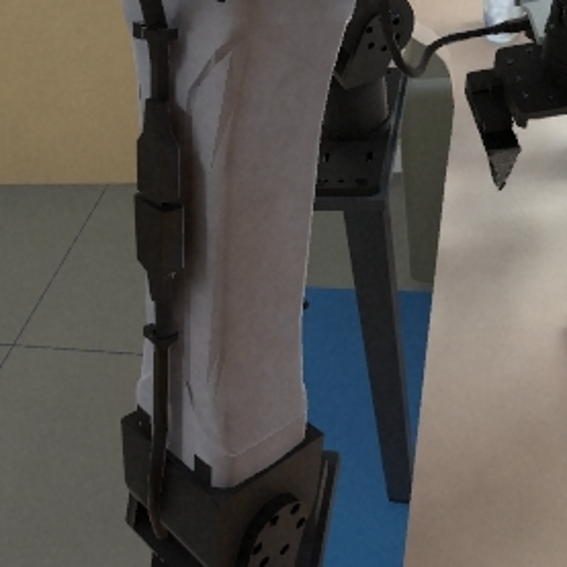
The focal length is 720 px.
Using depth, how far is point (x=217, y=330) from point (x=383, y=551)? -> approx. 102.2 centimetres
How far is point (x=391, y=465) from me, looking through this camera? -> approx. 112.1 centimetres
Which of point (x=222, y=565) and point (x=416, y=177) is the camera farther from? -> point (x=416, y=177)
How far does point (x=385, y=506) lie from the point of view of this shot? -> approx. 122.1 centimetres
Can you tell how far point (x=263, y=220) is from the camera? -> approx. 24.3 centimetres
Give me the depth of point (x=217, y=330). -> approx. 25.4 centimetres
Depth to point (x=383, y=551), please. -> approx. 116.8 centimetres
